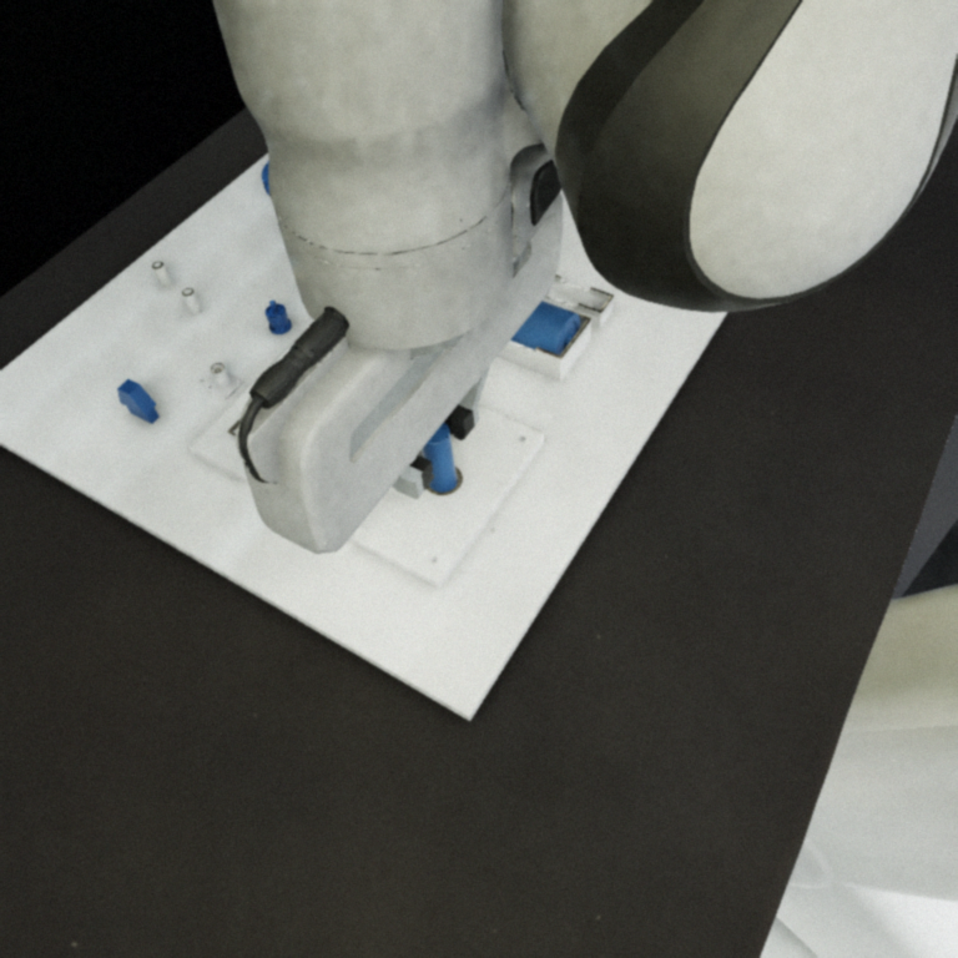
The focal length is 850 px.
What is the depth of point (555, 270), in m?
0.43
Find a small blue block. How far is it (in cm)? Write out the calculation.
Pixel: (127, 392)
Opposite edges: (121, 384), (156, 420)
Apparent size = sqrt((156 - 121)^2 + (420 - 384)^2) = 50 px
Real size ≈ 2.9 cm
Depth = focal length * real size / apparent size = 850 * 2.9 / 50 = 49.3 cm
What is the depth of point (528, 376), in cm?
51.5
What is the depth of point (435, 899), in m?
0.35
